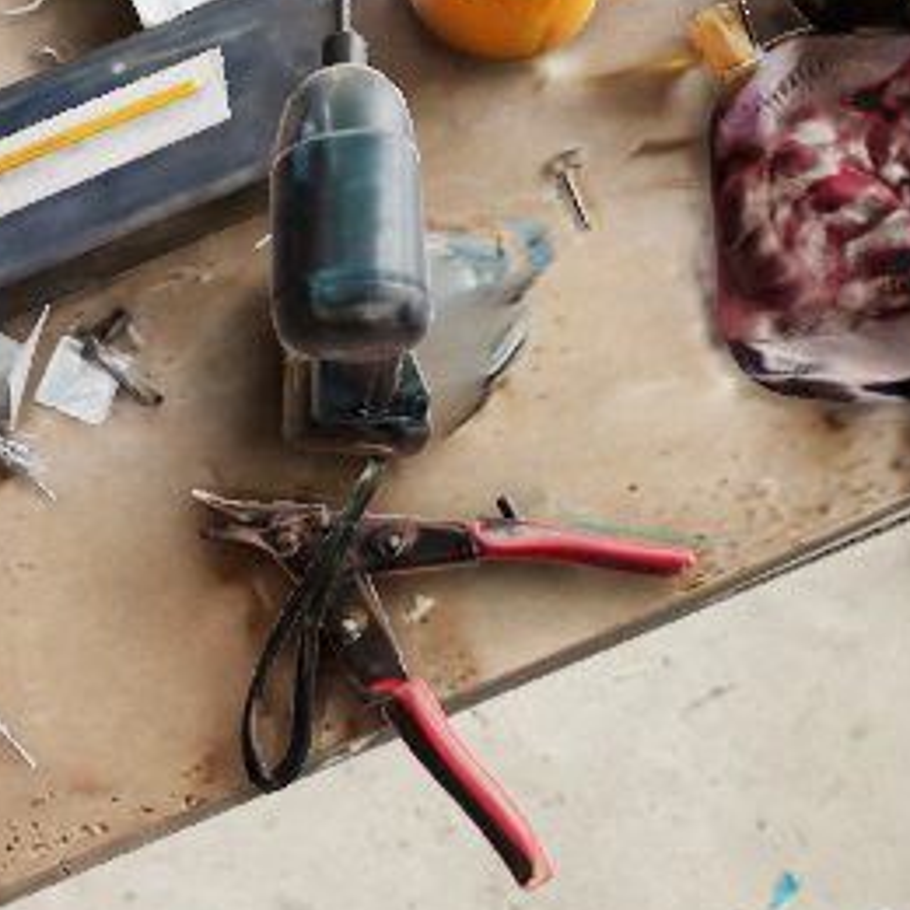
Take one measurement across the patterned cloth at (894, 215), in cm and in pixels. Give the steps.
Real span ≈ 20.2 cm
Edge pixels: (894, 35), (894, 405)
Apparent span = 405 - 35 = 370 px
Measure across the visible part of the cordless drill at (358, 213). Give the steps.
Real span ≈ 6.2 cm
Edge pixels: (270, 213), (423, 213)
Apparent span = 423 - 270 = 153 px
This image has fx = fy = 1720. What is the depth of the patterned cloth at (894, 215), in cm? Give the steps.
Distance from the camera = focal length · real span / apparent span = 1720 · 20.2 / 370 = 93.9 cm
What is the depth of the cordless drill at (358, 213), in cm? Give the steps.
Distance from the camera = focal length · real span / apparent span = 1720 · 6.2 / 153 = 69.7 cm
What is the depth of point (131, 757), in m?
0.872
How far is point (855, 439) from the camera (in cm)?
89.7
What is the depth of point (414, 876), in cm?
169.6
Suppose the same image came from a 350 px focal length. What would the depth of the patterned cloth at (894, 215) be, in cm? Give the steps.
Distance from the camera = focal length · real span / apparent span = 350 · 20.2 / 370 = 19.1 cm
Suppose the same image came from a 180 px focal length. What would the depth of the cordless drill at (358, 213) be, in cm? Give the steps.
Distance from the camera = focal length · real span / apparent span = 180 · 6.2 / 153 = 7.3 cm
